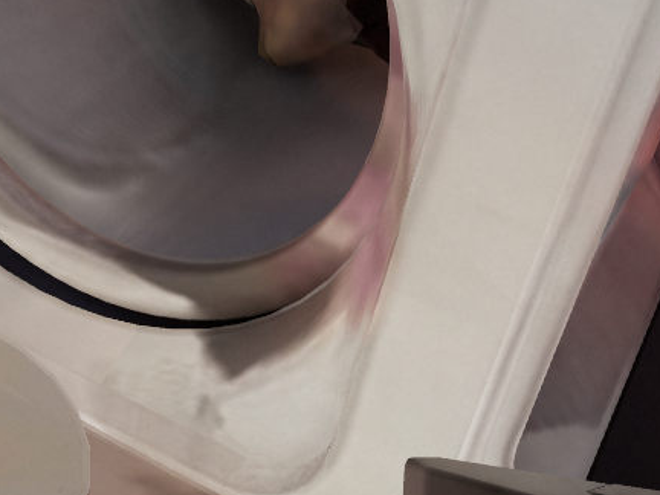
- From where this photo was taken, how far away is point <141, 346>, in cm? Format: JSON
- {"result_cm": 41.9}
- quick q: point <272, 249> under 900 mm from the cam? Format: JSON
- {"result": true}
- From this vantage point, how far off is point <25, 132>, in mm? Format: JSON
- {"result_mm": 488}
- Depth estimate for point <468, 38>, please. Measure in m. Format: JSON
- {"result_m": 0.297}
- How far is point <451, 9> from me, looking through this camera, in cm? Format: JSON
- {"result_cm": 30.9}
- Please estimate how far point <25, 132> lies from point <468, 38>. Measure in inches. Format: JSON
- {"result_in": 9.6}
